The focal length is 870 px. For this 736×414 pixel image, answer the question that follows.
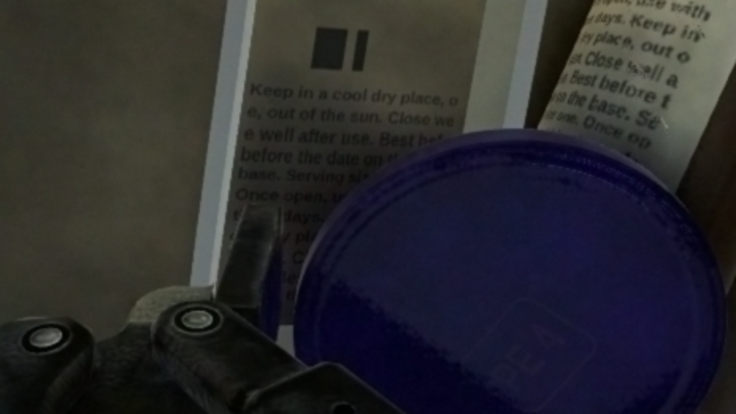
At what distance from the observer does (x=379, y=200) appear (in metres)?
0.17

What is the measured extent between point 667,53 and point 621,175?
0.03m

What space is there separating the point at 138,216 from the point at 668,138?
4.27 inches

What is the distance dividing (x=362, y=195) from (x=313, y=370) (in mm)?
72

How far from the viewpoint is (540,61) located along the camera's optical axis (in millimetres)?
214

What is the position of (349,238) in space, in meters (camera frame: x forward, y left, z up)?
(0.172, 0.004, -0.006)

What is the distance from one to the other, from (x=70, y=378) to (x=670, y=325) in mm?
123

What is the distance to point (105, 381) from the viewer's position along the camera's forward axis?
10.9 cm

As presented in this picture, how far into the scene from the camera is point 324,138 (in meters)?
0.19

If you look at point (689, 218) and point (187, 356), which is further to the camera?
point (689, 218)

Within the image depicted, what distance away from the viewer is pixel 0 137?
0.17 m

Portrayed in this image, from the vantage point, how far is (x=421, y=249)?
173 millimetres

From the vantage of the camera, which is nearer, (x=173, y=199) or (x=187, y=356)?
(x=187, y=356)

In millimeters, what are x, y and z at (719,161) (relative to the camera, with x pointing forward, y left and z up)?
(178, -69, 9)

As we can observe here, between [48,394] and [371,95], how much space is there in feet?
0.37

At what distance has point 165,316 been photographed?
0.11 meters

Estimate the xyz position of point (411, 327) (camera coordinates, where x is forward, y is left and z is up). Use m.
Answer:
(0.180, -0.009, -0.024)

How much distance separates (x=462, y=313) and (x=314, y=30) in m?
0.07

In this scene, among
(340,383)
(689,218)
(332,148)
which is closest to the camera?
(340,383)

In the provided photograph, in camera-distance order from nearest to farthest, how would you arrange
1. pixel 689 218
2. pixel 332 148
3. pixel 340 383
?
1. pixel 340 383
2. pixel 689 218
3. pixel 332 148

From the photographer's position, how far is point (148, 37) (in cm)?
17.2

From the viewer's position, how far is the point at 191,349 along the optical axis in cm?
10.7

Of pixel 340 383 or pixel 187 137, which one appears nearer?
pixel 340 383
